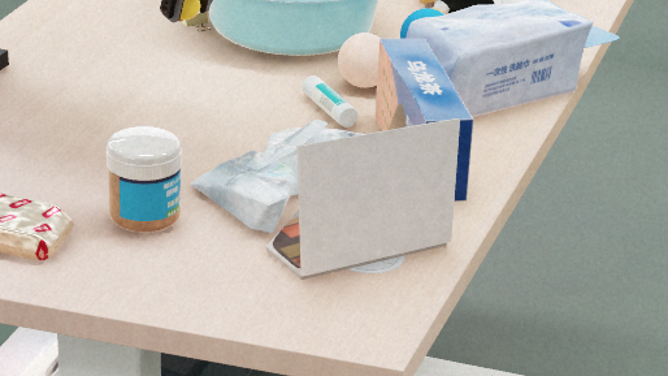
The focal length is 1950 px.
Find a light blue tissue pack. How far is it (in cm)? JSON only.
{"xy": [472, 51], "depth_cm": 208.0}
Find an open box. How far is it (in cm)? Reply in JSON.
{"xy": [393, 211], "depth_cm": 182.0}
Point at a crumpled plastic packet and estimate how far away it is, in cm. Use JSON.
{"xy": [248, 194], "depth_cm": 186.6}
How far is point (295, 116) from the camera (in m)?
2.100
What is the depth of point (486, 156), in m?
2.056
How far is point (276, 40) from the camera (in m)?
2.210
